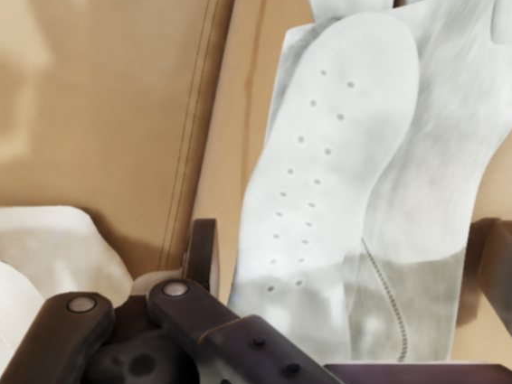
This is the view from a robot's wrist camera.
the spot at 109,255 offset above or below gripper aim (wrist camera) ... 4 inches down
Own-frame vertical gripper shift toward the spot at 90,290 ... Down
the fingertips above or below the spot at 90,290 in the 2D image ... Above
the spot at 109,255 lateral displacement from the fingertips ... 5 inches left
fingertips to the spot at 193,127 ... 9 inches
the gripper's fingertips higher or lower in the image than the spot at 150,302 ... Higher
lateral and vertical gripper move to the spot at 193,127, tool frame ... 3 inches left and 1 inch down
